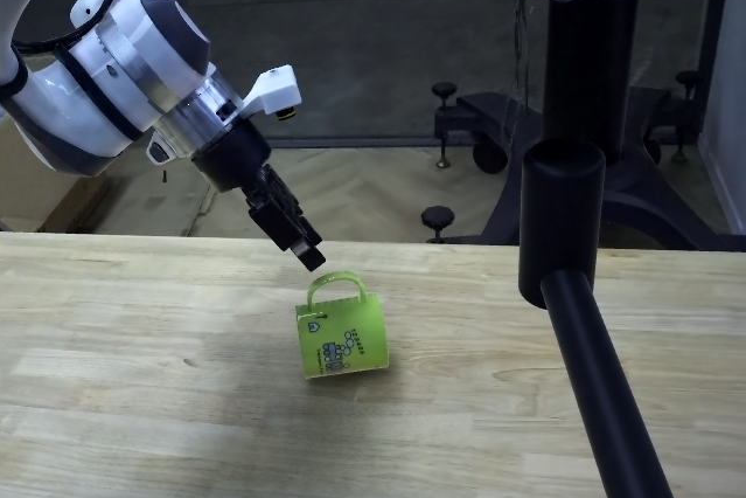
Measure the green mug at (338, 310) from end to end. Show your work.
Physical size ≈ 11.5 cm
Edge pixels: (333, 272), (347, 372)
Size in pixels = √((347 − 333)² + (372 − 272)²) = 101 px
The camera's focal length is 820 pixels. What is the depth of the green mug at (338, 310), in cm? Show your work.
Distance = focal length × physical size / size in pixels = 820 × 11.5 / 101 = 93.4 cm
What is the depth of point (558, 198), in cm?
32.0
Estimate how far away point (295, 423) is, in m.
0.894
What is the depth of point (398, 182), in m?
2.708
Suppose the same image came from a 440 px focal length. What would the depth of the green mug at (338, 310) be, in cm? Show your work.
Distance = focal length × physical size / size in pixels = 440 × 11.5 / 101 = 50.1 cm
